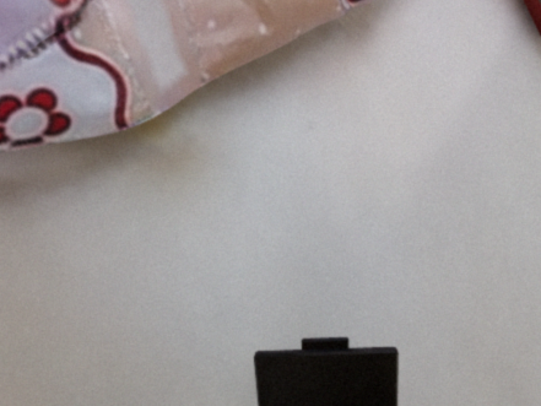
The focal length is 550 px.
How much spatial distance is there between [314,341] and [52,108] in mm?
113

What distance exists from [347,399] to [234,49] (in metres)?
0.150

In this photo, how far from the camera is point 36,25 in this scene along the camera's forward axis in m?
0.164

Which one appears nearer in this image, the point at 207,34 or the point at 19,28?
the point at 19,28

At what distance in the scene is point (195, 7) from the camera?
0.204m

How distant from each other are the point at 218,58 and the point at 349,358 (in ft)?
0.470

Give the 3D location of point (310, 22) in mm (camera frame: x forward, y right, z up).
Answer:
(234, 17, 75)

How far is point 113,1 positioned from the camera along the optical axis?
18.8cm

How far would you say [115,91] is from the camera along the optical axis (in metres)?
0.181

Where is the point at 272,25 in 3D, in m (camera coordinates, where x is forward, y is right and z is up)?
(0.219, 0.001, 0.069)

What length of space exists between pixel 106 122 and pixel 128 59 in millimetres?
24

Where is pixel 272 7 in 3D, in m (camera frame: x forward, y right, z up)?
(0.220, 0.001, 0.076)

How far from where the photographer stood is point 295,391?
9.3cm

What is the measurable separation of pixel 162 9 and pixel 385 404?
0.515 ft

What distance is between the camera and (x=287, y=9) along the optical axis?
225 mm

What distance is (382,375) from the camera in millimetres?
91

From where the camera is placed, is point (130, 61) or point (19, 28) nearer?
point (19, 28)

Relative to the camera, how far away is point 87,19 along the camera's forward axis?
179 mm

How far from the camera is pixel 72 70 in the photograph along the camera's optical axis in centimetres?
17.1
